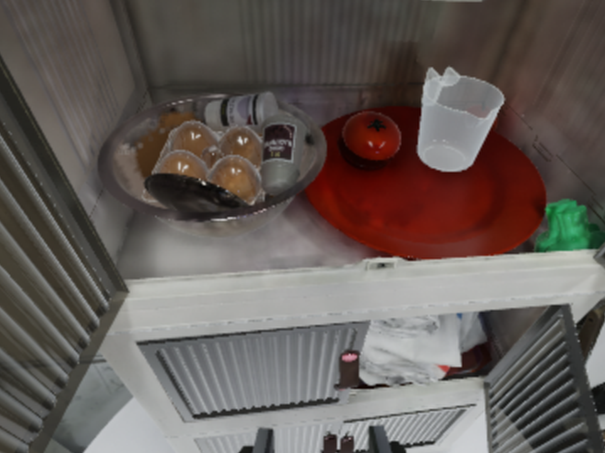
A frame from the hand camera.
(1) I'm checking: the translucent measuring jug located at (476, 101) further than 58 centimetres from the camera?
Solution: no
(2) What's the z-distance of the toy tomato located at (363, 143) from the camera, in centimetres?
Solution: Looks like 40.2 centimetres.
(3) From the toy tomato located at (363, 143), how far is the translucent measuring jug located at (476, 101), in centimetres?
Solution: ~14.1 centimetres
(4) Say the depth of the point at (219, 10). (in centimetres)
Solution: 39.7 centimetres or so.
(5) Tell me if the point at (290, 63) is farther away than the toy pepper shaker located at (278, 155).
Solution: yes
